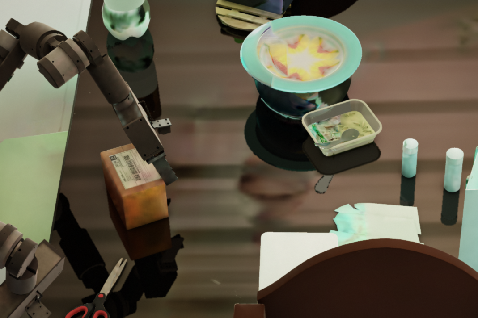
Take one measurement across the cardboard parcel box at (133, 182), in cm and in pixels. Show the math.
Real span: about 16.1 cm
Opposite edges: (122, 146), (147, 223)
Apparent span = sqrt((147 - 122)^2 + (223 - 146)^2) = 81 px
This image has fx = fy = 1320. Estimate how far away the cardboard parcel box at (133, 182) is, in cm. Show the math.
Depth = focal length * real span / apparent span = 1320 * 16.1 / 81 = 262.4 cm
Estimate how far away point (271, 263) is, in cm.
218.7
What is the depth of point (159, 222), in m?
2.540
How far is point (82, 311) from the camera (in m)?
2.379
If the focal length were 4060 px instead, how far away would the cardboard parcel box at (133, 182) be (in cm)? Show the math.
Depth = focal length * real span / apparent span = 4060 * 16.1 / 81 = 807.0 cm
